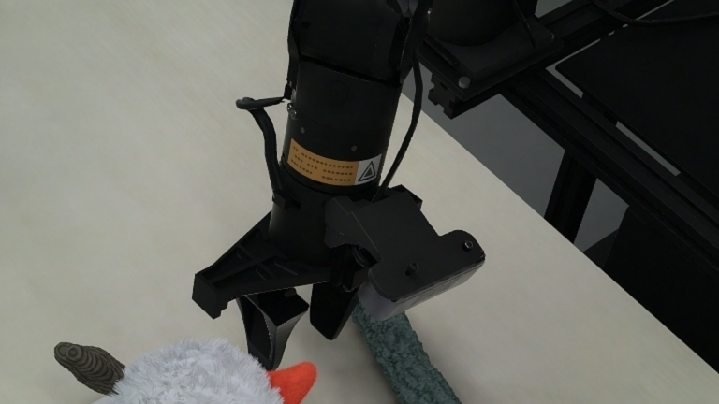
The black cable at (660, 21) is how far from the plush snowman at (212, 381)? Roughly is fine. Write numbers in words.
sixty-one centimetres
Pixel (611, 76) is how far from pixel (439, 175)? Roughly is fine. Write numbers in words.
nineteen centimetres
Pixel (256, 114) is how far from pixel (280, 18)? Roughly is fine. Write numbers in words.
thirty-six centimetres
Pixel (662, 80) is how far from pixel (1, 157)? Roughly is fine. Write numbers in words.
fifty-four centimetres
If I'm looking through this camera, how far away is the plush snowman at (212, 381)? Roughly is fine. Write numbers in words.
fifty-two centimetres
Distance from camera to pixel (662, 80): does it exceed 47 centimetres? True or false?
true
